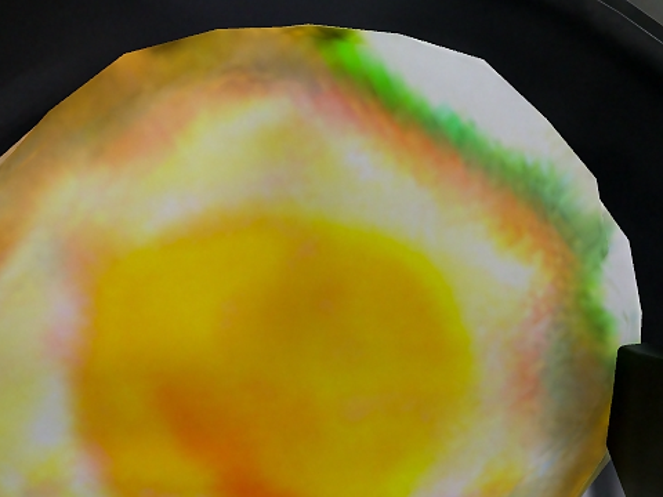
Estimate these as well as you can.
camera range to point 72,151: 9.4 centimetres
depth to point 368,210: 9.9 centimetres
range to point 95,218: 9.5 centimetres
point 147,323 distance from viewpoint: 9.9 centimetres
more remote of point 444,0 and point 283,431: point 444,0
Euclidean point 444,0–point 147,323: 8.3 centimetres
